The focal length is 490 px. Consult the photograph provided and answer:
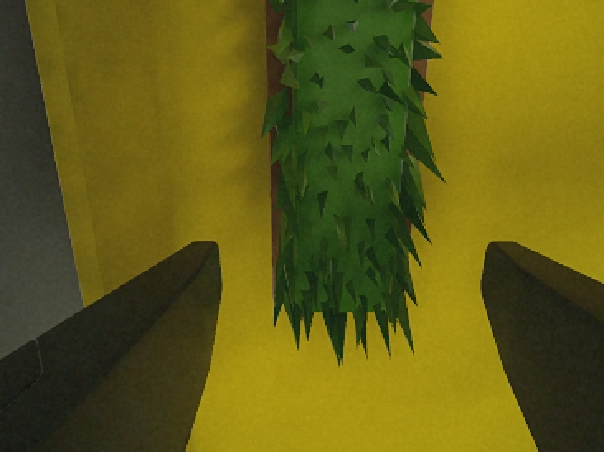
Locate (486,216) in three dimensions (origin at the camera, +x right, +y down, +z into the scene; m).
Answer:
(0.044, -0.002, 0.116)

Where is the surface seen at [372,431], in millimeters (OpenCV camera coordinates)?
(21, 60, 149)

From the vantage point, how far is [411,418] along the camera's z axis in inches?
5.76

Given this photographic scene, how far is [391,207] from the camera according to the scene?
0.291ft

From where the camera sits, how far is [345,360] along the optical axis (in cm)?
13.6

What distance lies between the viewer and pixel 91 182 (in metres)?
0.09

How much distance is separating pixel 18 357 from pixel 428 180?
0.09 meters

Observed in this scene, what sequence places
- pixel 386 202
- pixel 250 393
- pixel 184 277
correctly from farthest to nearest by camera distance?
pixel 250 393
pixel 386 202
pixel 184 277

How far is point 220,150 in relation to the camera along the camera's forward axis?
0.358 feet

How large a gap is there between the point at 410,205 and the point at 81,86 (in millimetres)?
62

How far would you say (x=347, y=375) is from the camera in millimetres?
139

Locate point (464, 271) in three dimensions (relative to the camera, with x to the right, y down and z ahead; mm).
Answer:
(41, 11, 123)

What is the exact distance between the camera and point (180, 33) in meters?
0.10

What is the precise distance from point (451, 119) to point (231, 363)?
85 millimetres

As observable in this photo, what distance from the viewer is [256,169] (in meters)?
0.11

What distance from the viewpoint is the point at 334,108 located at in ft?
0.27

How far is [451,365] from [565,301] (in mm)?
82

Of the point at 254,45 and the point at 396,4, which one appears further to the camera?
the point at 254,45

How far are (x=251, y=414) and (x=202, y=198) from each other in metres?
0.07

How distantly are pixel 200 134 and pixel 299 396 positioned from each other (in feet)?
0.26

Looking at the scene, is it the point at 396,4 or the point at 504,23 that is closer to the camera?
the point at 396,4

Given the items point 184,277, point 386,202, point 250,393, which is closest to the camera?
point 184,277

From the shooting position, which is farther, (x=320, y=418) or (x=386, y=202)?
(x=320, y=418)
